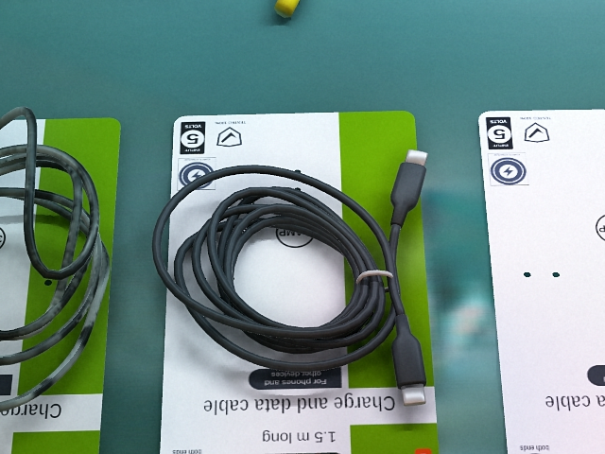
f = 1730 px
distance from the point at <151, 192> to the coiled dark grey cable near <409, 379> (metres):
0.142
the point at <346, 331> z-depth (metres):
0.637
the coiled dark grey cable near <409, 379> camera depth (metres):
0.626
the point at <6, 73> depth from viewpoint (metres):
0.742
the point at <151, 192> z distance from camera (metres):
0.700
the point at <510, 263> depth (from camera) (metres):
0.671
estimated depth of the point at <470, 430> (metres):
0.628
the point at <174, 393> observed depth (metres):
0.638
